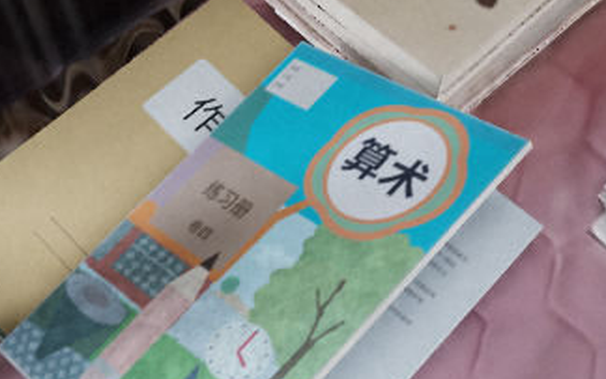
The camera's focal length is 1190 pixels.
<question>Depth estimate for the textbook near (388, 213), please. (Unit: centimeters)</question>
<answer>63cm</answer>
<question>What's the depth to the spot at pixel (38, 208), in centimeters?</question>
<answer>73cm</answer>
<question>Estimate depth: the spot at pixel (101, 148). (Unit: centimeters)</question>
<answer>75cm</answer>
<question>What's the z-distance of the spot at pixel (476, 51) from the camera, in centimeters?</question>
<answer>70cm</answer>
